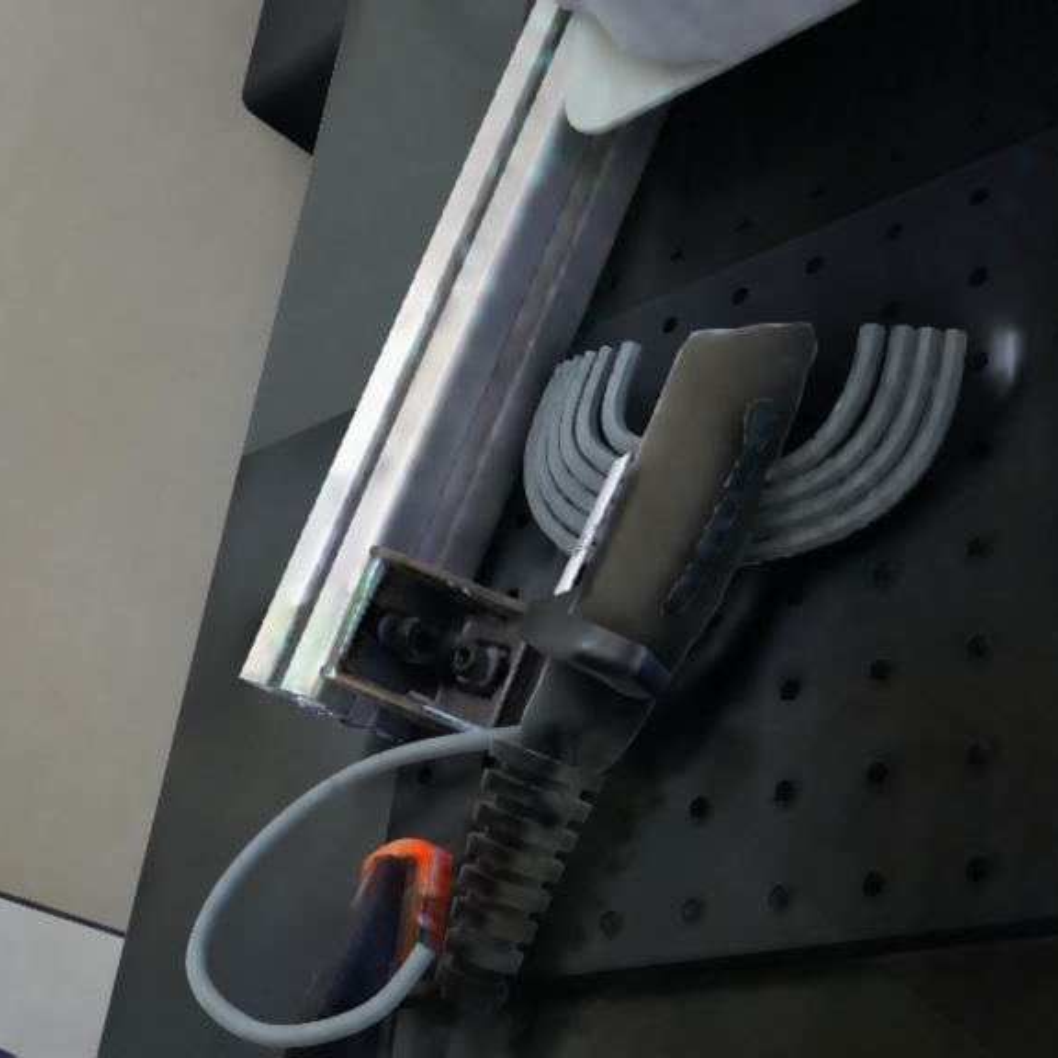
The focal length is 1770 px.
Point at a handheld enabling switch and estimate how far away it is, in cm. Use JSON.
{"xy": [671, 491], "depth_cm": 43.2}
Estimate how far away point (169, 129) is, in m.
1.55
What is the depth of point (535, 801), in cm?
42.8
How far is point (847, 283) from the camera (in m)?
0.47
